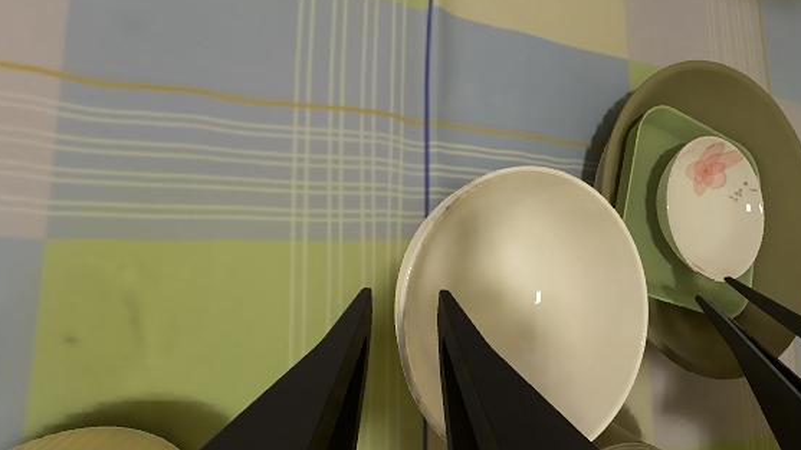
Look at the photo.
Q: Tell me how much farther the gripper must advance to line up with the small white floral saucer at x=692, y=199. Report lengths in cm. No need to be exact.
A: roughly 13 centimetres
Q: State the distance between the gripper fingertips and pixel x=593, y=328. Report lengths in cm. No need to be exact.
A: roughly 12 centimetres
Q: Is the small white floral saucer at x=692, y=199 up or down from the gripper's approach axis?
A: down
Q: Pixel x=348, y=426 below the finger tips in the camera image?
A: yes
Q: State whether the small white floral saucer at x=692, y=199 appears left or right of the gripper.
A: right
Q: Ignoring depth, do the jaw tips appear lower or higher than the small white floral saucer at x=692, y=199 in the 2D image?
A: lower
